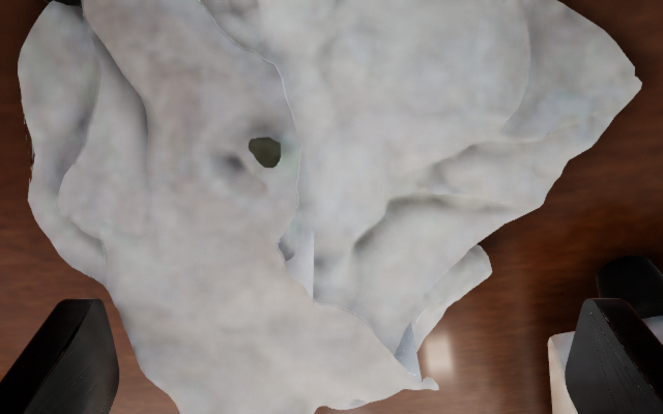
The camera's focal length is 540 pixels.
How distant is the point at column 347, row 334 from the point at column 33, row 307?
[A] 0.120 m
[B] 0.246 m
[A]
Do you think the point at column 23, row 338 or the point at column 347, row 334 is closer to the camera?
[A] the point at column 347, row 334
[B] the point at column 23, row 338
[A]
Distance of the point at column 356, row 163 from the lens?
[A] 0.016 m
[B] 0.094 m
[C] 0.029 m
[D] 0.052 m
[B]
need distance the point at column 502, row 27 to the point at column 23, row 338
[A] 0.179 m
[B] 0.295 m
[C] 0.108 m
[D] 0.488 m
[A]
